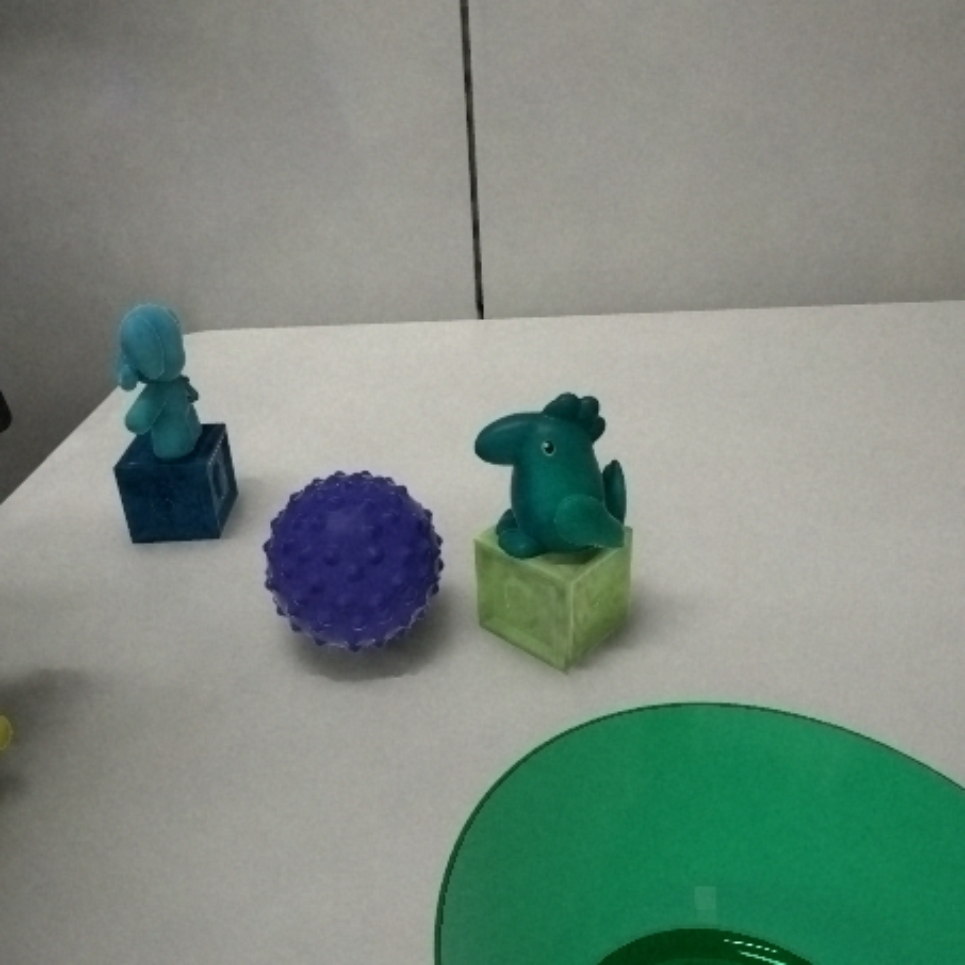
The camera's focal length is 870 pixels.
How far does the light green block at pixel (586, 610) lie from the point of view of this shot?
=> It's about 41 centimetres away.
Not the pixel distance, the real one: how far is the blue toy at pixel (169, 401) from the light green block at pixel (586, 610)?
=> Best guess: 26 centimetres.
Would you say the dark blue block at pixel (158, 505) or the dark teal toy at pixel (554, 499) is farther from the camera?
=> The more distant is the dark blue block.
